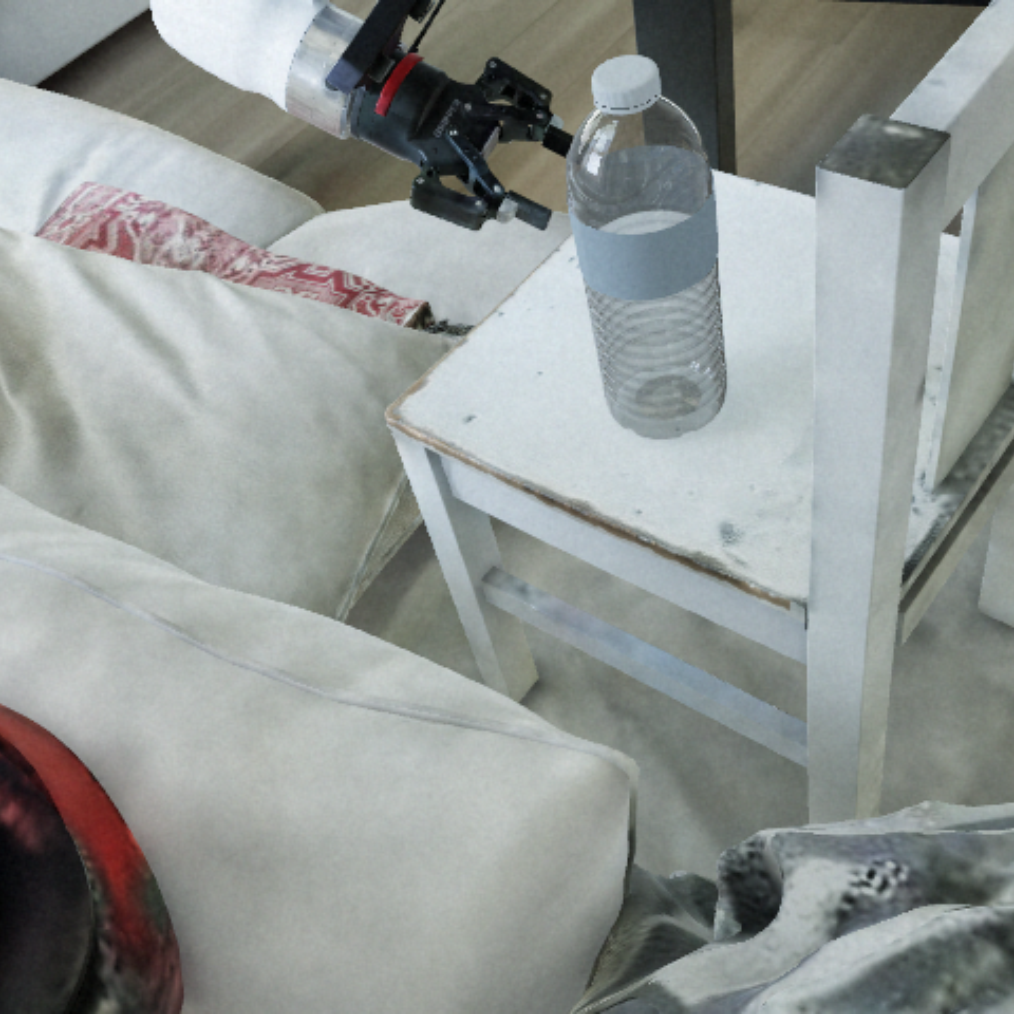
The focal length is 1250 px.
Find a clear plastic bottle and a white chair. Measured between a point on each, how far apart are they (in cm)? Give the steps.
Clear plastic bottle: pixel (647, 186), depth ≈ 52.5 cm
White chair: pixel (848, 343), depth ≈ 41.8 cm
Offset across the image ≈ 9.7 cm
Depth offset = 52.5 − 41.8 = 10.7 cm
Total distance = √(offset across the image² + depth offset²) = √(9.7² + 10.7²) = 14.4 cm
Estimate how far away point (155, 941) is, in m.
0.41
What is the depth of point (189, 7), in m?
0.94
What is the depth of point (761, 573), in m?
0.57
